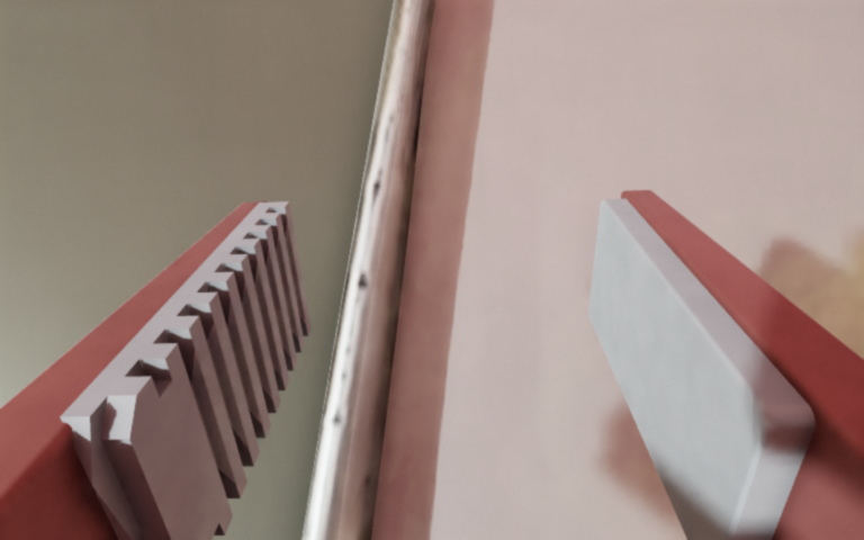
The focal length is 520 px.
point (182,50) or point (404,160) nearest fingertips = Point (404,160)
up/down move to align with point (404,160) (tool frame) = Down: 0.015 metres
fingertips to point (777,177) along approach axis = 0.135 metres
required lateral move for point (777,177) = Right
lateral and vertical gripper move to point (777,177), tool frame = Right: 0.128 metres, then down: 0.028 metres
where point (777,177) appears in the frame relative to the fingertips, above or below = Above
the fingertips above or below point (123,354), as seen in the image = Above
